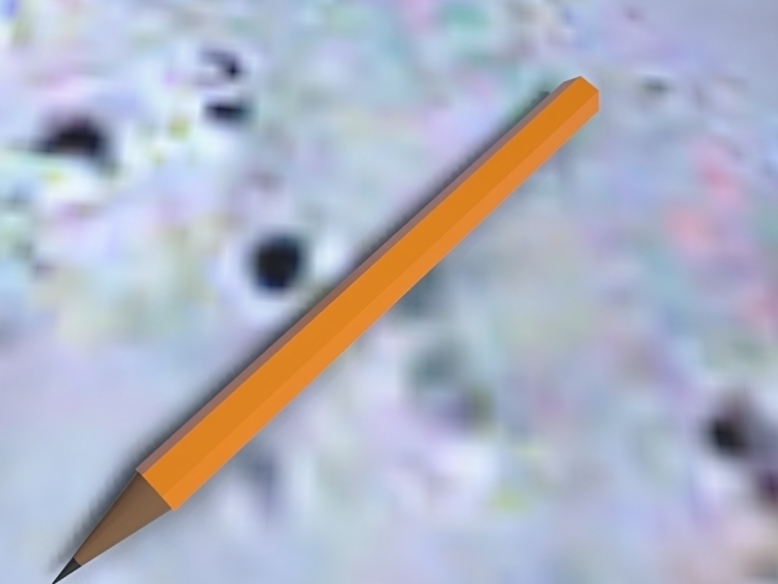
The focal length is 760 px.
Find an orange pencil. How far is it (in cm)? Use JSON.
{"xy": [200, 446], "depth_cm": 10.0}
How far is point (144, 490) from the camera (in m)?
0.098
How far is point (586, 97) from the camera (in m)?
0.125
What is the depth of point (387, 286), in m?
0.110
